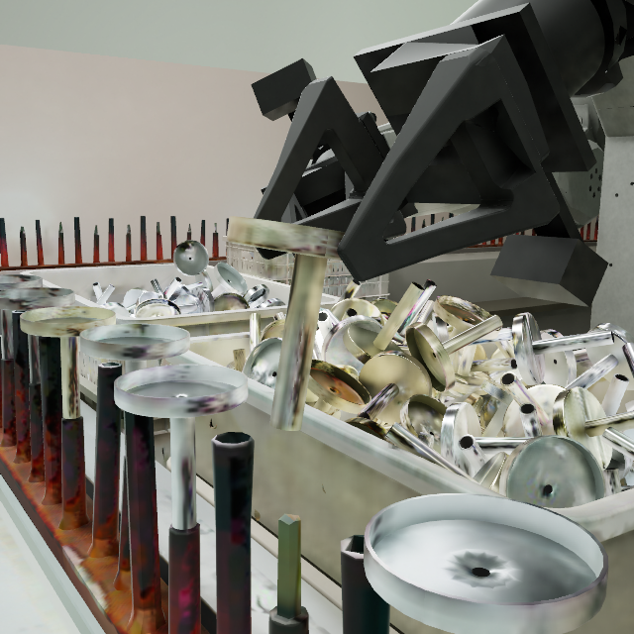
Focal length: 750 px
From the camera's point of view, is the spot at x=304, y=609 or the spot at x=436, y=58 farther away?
the spot at x=304, y=609
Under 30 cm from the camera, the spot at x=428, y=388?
no
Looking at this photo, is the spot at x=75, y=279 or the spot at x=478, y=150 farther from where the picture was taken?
the spot at x=75, y=279
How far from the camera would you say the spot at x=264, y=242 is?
25.5 cm
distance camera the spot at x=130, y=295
138.1 cm
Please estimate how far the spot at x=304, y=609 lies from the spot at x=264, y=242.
15.5 cm
